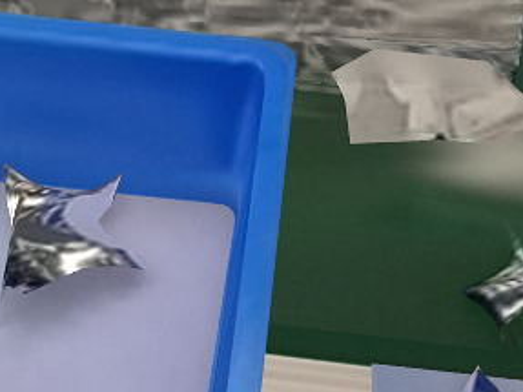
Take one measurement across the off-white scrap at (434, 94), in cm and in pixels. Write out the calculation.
Actual size ≈ 5.5 cm
Opposite edges: (434, 54), (434, 140)
Size in pixels = 140 - 54 = 86 px
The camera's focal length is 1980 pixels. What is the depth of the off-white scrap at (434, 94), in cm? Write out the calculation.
Depth = focal length × actual size / size in pixels = 1980 × 5.5 / 86 = 126.6 cm
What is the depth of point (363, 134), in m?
1.238
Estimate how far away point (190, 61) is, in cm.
89.4
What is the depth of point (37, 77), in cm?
90.5
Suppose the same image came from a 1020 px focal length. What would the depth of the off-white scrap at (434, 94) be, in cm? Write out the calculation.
Depth = focal length × actual size / size in pixels = 1020 × 5.5 / 86 = 65.2 cm
